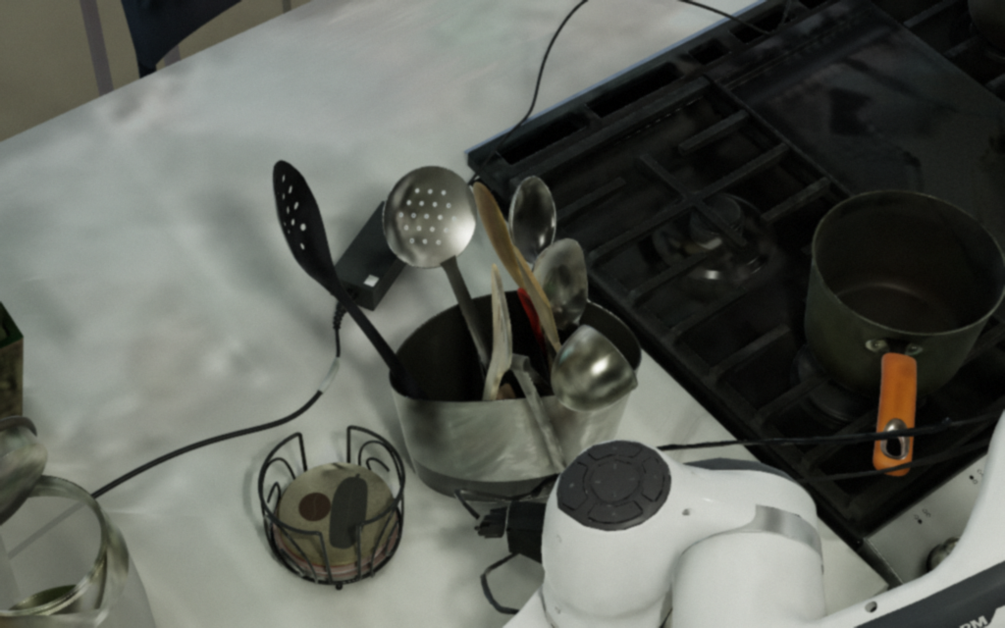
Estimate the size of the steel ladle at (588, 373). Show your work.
True span ≈ 6.0 cm
Edge pixels: (559, 401), (617, 348)
Span in the image = √((617 - 559)² + (401 - 348)²) = 79 px
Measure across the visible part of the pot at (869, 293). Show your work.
True span ≈ 19.2 cm
Edge pixels: (835, 381), (947, 202)
Span in the image = √((947 - 835)² + (381 - 202)²) = 211 px
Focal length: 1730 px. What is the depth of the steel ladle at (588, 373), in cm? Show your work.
Distance = focal length × true span / span in the image = 1730 × 6.0 / 79 = 131.4 cm
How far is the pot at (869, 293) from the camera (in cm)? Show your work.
Distance = focal length × true span / span in the image = 1730 × 19.2 / 211 = 157.4 cm
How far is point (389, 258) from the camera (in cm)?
165.5
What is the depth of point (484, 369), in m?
1.533
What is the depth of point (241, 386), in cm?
159.1
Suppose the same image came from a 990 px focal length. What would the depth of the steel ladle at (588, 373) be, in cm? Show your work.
Distance = focal length × true span / span in the image = 990 × 6.0 / 79 = 75.2 cm
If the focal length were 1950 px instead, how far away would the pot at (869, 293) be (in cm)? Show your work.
Distance = focal length × true span / span in the image = 1950 × 19.2 / 211 = 177.4 cm
